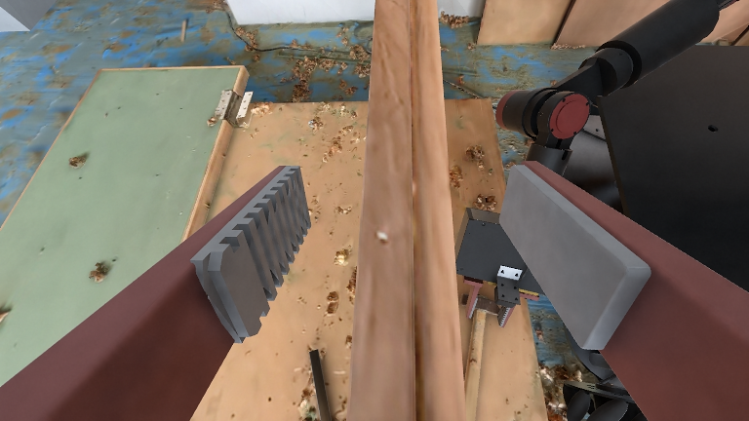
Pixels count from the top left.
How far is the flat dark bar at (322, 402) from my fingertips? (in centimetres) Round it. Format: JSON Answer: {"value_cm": 45}
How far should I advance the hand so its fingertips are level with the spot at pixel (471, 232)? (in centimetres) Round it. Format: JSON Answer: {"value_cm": 22}
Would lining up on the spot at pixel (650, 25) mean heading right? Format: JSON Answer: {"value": true}
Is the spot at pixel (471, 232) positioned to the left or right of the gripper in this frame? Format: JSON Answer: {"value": "right"}
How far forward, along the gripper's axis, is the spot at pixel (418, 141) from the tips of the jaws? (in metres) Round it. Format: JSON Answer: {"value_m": 0.02}
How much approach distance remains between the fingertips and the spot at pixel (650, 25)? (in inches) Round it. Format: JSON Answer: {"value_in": 12}
